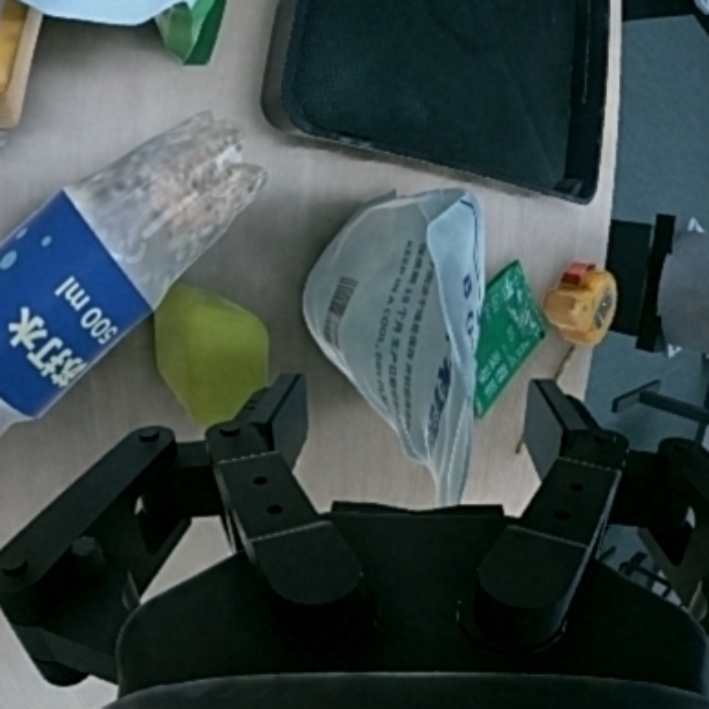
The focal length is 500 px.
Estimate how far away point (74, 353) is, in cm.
15.0
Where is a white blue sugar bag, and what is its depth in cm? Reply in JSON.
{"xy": [380, 315], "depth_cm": 20.9}
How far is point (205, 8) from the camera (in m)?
0.16
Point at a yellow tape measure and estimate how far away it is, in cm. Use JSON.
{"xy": [574, 317], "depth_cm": 39.8}
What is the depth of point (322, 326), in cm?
24.6
